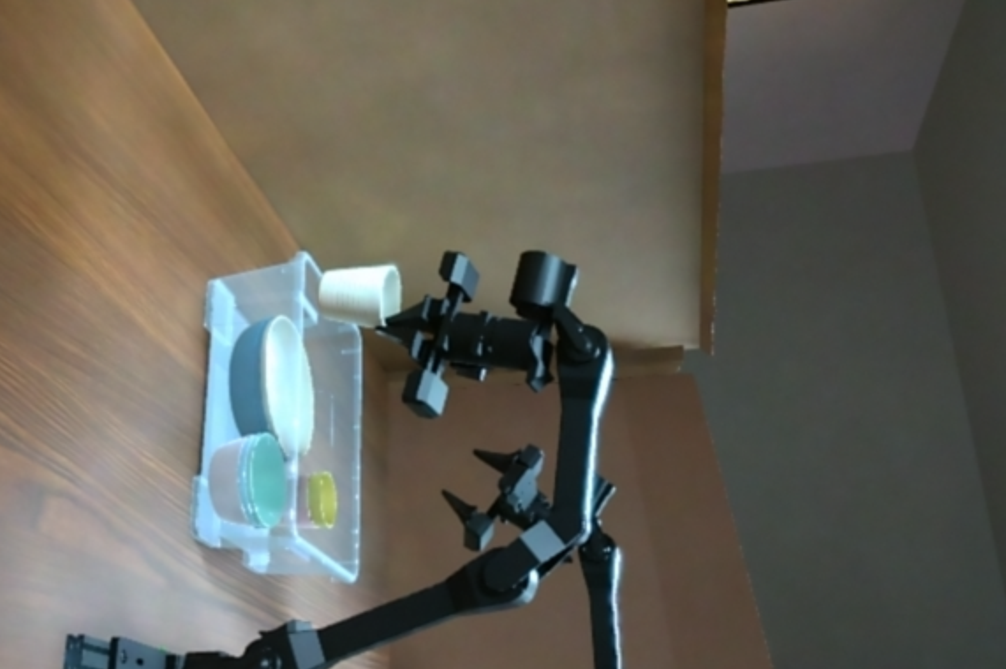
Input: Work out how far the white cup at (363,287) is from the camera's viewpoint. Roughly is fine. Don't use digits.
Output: Four feet
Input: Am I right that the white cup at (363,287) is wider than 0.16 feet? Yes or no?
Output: Yes
